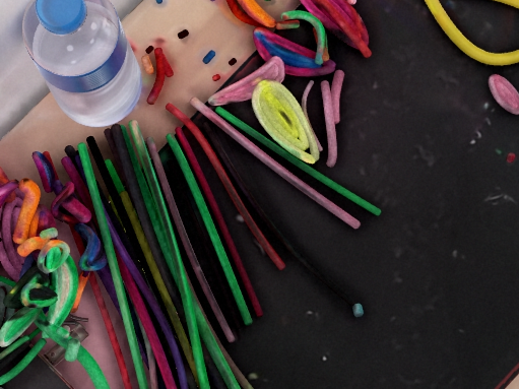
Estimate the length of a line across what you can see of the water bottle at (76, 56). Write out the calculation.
True span ≈ 6.1 cm
Endpoints: (41, 74), (124, 33)
Apparent span = √((124 − 41)² + (74 − 33)²) = 93 px
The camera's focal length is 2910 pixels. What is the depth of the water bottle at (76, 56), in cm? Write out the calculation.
Distance from the camera = focal length × true span ÷ apparent span = 2910 × 6.1 ÷ 93 = 190.9 cm
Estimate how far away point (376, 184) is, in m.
2.034
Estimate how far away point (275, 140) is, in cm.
203.9
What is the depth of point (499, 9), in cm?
206.1
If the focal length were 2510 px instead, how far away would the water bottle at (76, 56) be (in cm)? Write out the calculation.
Distance from the camera = focal length × true span ÷ apparent span = 2510 × 6.1 ÷ 93 = 164.6 cm
